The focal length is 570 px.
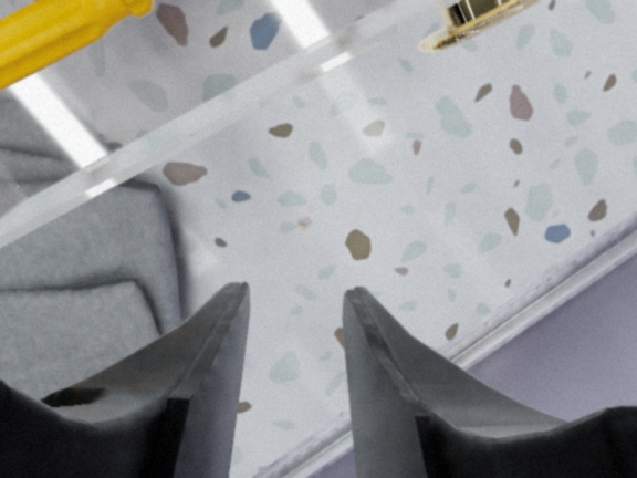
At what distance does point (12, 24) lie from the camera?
0.169 meters

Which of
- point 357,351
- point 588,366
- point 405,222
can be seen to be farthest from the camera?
point 588,366

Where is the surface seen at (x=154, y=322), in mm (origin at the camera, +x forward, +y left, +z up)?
(285, 82, -42)

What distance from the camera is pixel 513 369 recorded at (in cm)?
38.8

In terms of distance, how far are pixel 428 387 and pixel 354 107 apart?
0.231m

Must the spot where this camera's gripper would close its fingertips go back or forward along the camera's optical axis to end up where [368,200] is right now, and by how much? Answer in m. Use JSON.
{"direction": "forward", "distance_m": 0.170}

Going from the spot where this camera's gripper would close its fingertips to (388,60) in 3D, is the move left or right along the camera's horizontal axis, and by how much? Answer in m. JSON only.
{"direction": "right", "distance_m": 0.040}

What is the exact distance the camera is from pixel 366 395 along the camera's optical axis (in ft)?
0.361

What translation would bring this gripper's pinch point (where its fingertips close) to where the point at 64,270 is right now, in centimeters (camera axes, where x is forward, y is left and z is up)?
(13.2, 11.8, -0.7)

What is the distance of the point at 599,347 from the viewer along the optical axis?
14.06 inches

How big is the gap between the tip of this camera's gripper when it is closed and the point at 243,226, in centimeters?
17.0

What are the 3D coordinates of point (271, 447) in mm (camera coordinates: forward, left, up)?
(357, 29, -130)

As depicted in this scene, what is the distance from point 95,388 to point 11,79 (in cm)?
13.9

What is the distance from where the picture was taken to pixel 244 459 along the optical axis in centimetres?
35.8

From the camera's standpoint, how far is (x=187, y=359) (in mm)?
90

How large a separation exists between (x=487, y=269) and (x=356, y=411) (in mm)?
231

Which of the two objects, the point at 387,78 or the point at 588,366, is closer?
the point at 387,78

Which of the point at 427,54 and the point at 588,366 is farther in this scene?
the point at 588,366

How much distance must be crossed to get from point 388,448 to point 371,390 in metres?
0.017

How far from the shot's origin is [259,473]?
0.376 m

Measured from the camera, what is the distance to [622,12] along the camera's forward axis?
0.978ft

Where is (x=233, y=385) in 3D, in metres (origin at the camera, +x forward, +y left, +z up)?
(0.123, 0.018, -0.032)

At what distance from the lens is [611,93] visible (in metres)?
0.311

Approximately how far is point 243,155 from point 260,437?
176mm

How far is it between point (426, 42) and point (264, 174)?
0.148 m

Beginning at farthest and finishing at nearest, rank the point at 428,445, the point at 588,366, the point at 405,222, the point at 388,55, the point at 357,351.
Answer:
the point at 588,366 > the point at 405,222 > the point at 388,55 > the point at 357,351 > the point at 428,445

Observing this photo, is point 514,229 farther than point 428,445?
Yes
